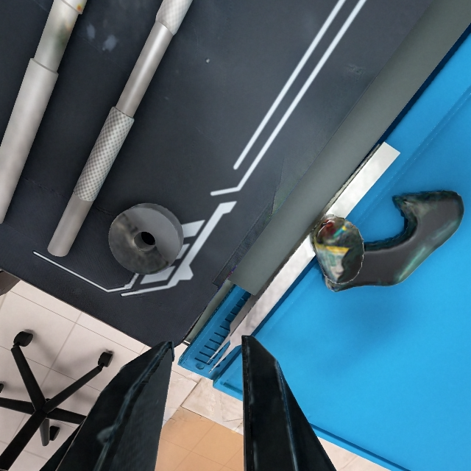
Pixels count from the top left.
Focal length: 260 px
Aligning the TCP with the grey spool requires a shift to the left.
In the end effector's own frame, reaching the silver craft knife located at (115, 140) takes a move of 36 millimeters left, 60 millimeters up and 37 millimeters forward.
The separation between the fingertips and the craft knife located at (29, 104) measures 104 millimeters.
